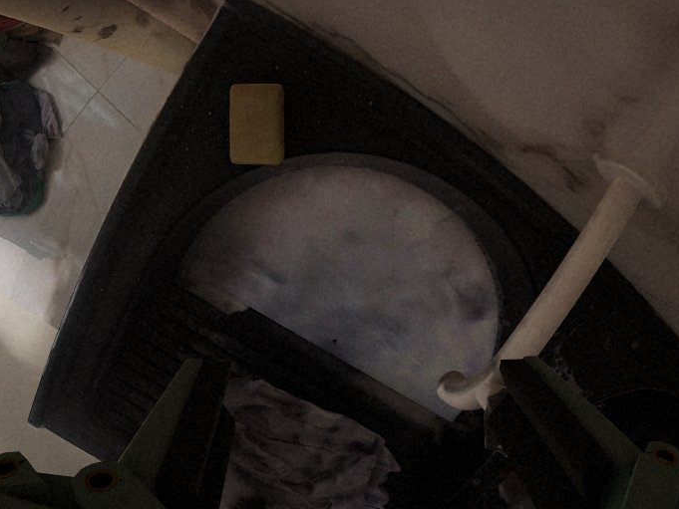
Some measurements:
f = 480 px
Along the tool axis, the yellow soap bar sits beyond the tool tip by 29.5 cm.
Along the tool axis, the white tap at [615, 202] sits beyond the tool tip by 6.6 cm.
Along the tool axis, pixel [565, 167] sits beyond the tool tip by 14.7 cm.
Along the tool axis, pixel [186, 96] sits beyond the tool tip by 30.8 cm.
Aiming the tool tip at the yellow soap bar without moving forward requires 6.2 cm to the left and 7.7 cm up.
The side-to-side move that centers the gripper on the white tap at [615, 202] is 12.8 cm to the right.
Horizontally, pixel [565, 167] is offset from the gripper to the right.
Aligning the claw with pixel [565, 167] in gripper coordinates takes 14.7 cm to the right and 6.1 cm up.
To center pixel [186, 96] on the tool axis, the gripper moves 12.0 cm to the left and 11.1 cm up.
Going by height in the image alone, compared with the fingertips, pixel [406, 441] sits lower.
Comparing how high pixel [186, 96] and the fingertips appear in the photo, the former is higher.
